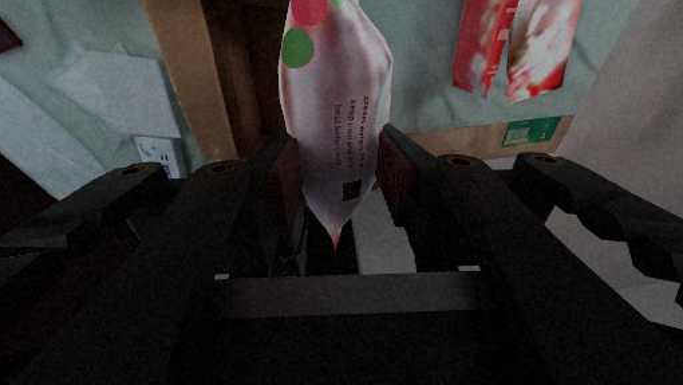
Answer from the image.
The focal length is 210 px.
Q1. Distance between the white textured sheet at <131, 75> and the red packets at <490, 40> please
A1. ~55.2 cm

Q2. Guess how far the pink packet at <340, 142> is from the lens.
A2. ~8.5 cm

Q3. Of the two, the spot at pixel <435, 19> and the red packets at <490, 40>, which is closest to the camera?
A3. The red packets at <490, 40>

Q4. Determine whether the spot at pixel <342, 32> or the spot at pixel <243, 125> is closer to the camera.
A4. The spot at pixel <342, 32>

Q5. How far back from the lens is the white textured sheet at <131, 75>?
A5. ~34.1 cm

